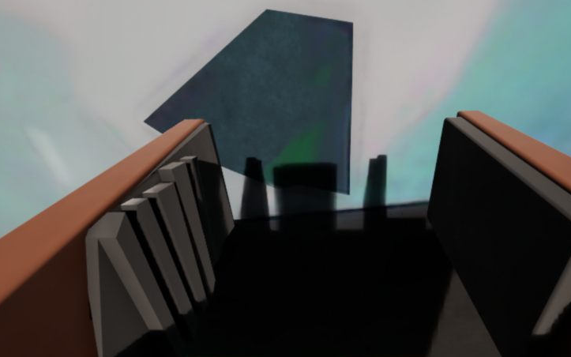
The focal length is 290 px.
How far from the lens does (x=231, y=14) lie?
0.107 m

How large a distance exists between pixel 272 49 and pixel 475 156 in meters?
0.087

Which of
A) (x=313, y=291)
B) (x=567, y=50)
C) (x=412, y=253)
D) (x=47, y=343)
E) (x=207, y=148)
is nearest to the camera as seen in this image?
(x=47, y=343)

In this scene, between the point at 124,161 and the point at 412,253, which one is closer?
the point at 124,161

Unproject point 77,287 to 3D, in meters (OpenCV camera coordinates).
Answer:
(-0.020, 0.011, 0.031)

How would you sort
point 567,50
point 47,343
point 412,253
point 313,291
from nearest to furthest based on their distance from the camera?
point 47,343
point 567,50
point 412,253
point 313,291

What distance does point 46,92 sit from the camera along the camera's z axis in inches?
5.13

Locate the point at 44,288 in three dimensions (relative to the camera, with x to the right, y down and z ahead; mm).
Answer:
(-21, 10, 28)

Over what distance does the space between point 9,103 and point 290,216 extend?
13.0cm

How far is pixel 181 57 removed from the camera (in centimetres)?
11.7

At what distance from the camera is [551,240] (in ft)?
0.094

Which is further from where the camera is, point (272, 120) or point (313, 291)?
point (313, 291)

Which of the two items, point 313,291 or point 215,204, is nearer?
point 215,204

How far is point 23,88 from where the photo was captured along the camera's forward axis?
13.0cm

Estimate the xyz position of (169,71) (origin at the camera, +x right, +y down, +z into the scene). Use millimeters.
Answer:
(-45, -43, 120)

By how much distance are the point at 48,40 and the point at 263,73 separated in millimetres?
83

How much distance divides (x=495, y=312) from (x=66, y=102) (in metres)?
0.162

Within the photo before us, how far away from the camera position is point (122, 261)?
34mm

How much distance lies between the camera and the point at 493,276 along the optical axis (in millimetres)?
40

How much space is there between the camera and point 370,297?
16.9cm

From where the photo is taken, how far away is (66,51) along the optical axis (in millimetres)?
121

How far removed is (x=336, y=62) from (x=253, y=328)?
0.170 metres

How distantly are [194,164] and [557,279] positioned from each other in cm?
5.0
